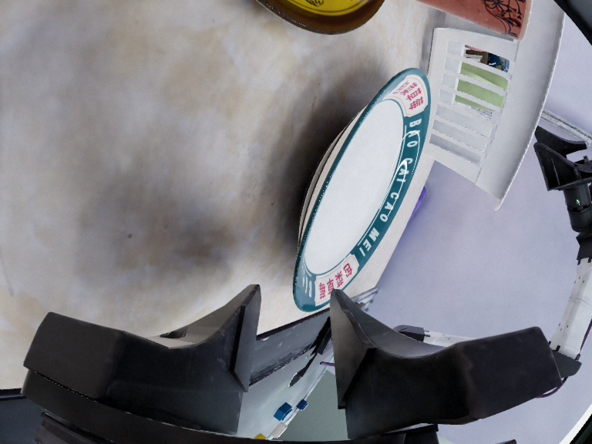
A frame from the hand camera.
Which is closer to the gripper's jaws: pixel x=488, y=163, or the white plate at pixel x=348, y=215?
the white plate at pixel x=348, y=215
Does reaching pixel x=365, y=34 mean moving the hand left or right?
right
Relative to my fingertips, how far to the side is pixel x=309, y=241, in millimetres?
right 10 millimeters
